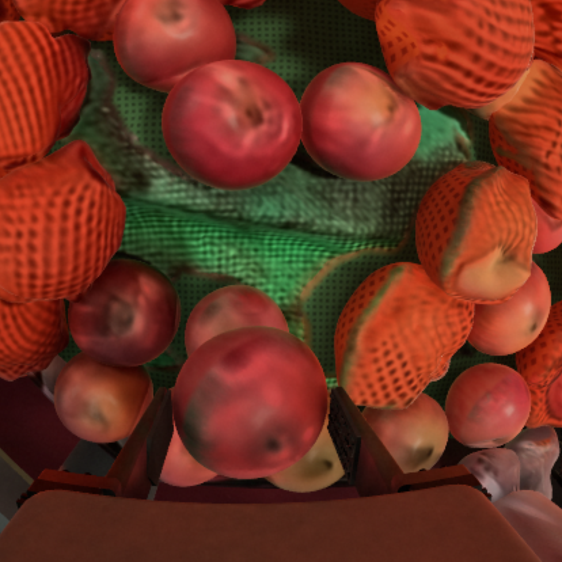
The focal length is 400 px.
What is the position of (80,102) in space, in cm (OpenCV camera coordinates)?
(-13.3, -12.2, 22.7)

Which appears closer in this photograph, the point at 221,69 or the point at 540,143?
the point at 221,69

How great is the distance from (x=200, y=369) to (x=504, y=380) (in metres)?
0.242

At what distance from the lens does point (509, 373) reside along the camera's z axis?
11.23 inches

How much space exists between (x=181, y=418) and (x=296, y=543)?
113 millimetres

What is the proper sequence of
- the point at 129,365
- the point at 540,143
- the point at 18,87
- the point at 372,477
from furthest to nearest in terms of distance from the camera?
the point at 129,365, the point at 540,143, the point at 18,87, the point at 372,477

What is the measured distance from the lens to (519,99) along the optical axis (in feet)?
0.711

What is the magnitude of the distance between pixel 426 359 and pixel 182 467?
18.8cm

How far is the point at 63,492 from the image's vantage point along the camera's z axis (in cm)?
8.7

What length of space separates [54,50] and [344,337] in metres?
0.274

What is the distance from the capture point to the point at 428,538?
0.077m

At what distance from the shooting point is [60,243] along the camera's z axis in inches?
7.86

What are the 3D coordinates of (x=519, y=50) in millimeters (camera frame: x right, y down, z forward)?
(120, -111, 150)

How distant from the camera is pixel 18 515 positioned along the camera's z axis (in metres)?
0.077

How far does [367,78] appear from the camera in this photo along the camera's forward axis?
0.201 metres

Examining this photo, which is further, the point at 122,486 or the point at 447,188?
the point at 447,188

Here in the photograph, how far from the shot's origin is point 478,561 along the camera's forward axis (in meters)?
0.067

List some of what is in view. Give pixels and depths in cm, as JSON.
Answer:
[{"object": "pink apple", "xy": [170, 44], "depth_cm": 19.1}, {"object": "red apple", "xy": [270, 383], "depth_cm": 17.3}, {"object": "orange netted apple", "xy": [482, 251], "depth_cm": 21.6}]
